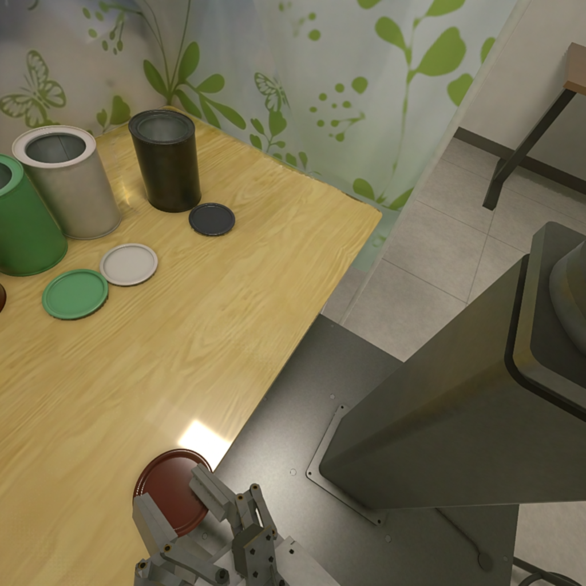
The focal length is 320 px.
Q: Would you say the black lid @ x=219, y=218 or the white lid @ x=126, y=259 is farther from the camera?
A: The black lid
Q: Quick one: depth of the black jar @ x=158, y=143? Use centimeters.
A: 49.9 cm
Q: i wonder if the black jar @ x=158, y=143 is wider than 20 cm
Reply YES or NO.
A: NO
